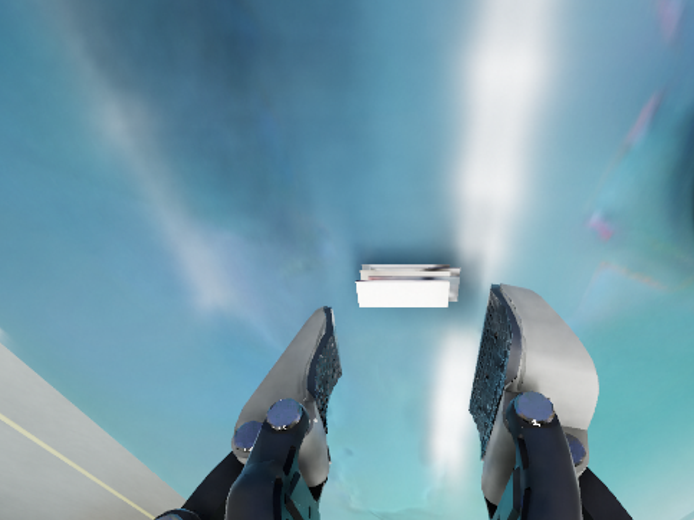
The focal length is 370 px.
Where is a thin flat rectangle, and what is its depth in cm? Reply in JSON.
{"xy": [374, 290], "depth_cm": 13.6}
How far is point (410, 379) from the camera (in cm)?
19.7
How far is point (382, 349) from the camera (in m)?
0.181
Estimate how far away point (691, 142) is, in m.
0.107
